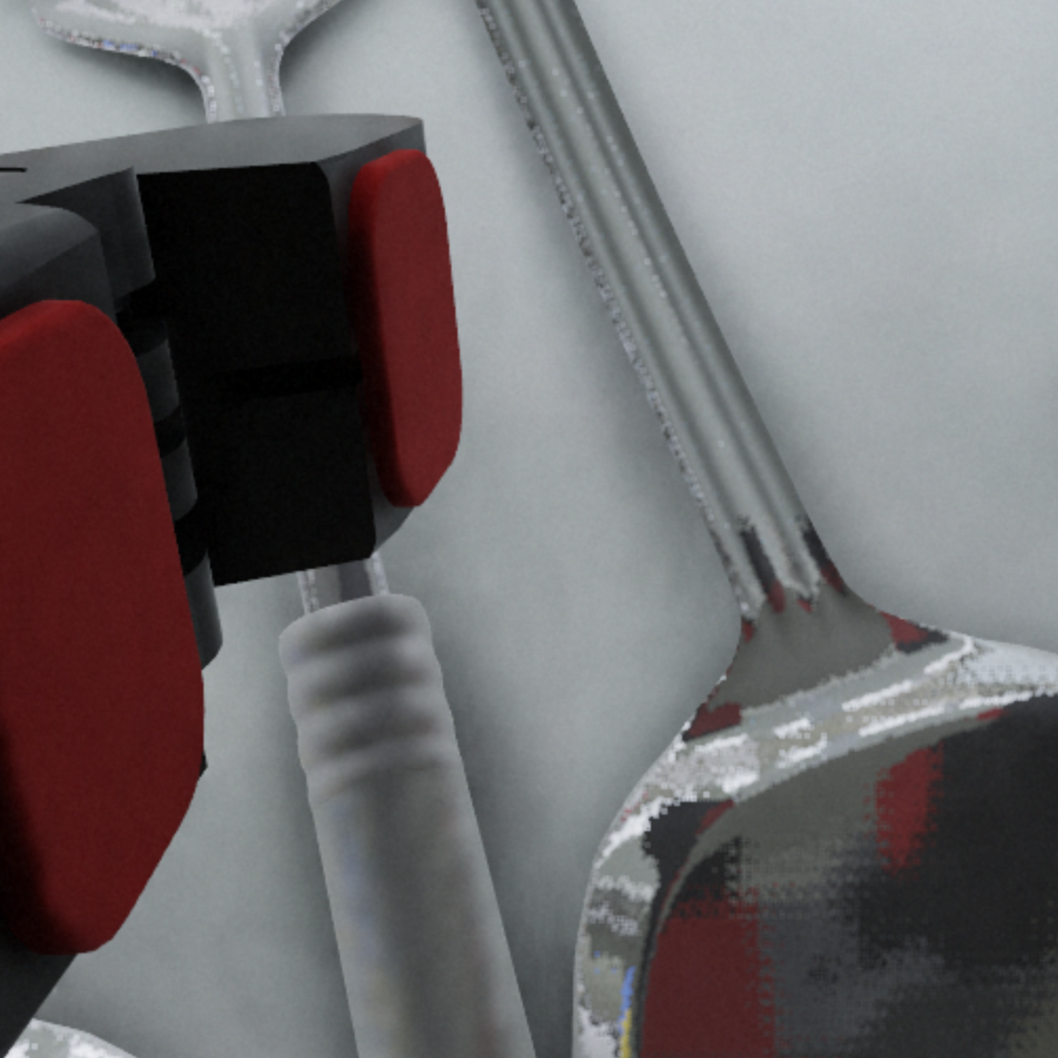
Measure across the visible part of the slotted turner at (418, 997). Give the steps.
True span ≈ 1.9 cm
Edges: (350, 1015), (513, 974)
Apparent span = √((513 - 350)² + (1015 - 974)²) = 168 px
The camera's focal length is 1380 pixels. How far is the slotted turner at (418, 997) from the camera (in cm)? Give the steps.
Distance = focal length × true span / apparent span = 1380 × 1.9 / 168 = 15.6 cm
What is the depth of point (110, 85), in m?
0.238
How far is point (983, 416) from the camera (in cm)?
20.8
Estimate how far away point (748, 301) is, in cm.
21.7
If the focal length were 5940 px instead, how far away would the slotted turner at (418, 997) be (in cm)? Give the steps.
Distance = focal length × true span / apparent span = 5940 × 1.9 / 168 = 67.2 cm
